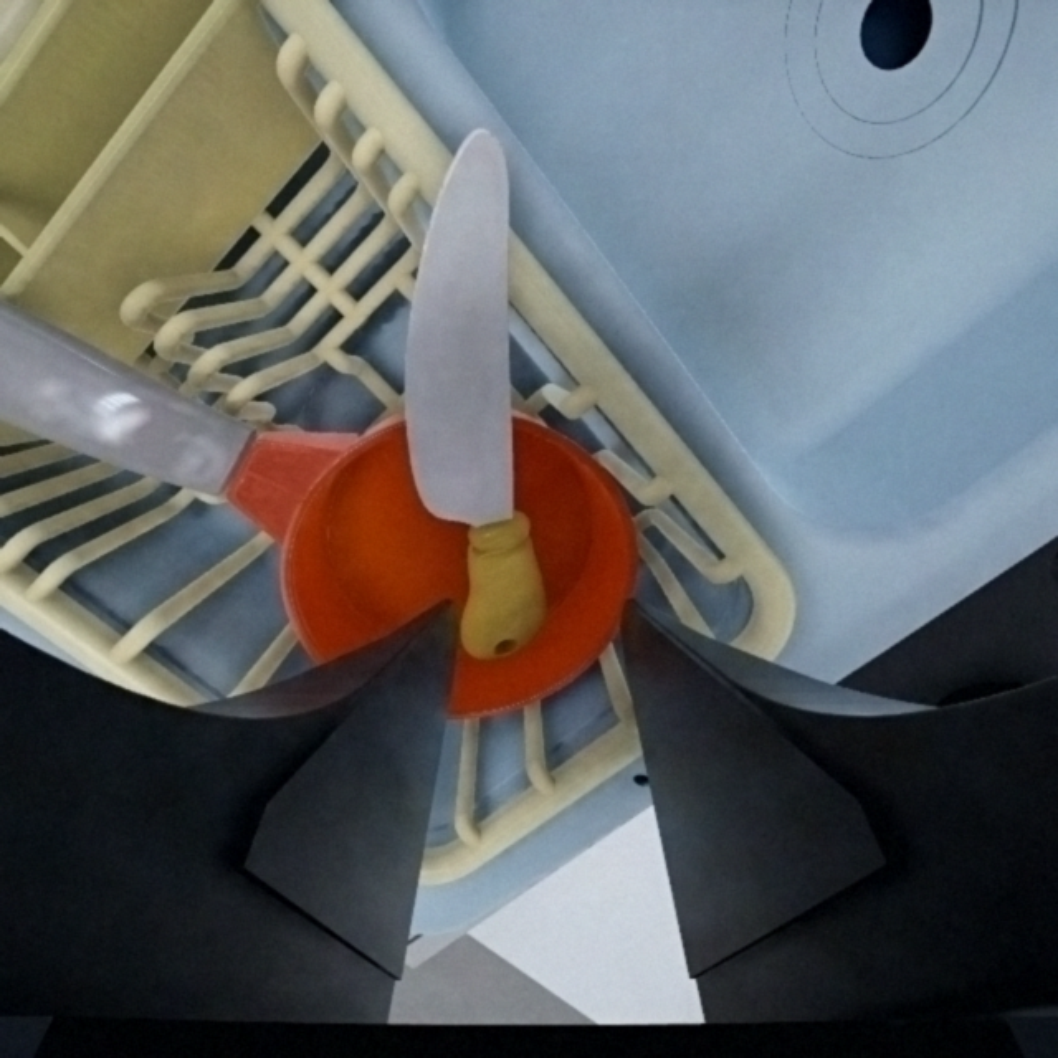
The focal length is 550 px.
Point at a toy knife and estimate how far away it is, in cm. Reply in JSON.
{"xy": [471, 478], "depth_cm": 12.4}
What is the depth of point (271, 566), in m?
0.182
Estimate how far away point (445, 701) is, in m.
0.119
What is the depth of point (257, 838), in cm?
4.2
